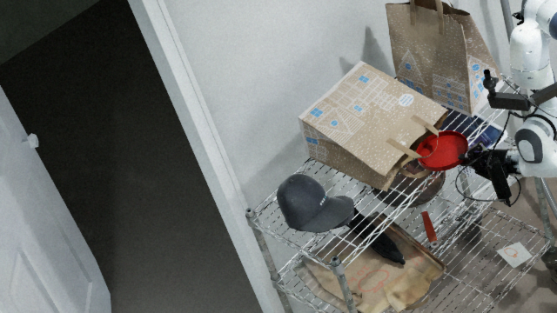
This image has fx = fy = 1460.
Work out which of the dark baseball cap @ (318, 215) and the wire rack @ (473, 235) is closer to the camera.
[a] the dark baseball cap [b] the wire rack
a

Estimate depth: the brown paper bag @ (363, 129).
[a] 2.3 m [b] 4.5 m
b

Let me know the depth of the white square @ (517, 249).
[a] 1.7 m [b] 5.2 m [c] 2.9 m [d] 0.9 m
b

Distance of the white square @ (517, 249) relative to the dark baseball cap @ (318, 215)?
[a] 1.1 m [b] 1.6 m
a

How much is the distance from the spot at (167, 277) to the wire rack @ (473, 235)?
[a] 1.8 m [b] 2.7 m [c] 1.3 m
c

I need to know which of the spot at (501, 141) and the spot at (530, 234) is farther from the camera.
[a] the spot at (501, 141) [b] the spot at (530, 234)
b

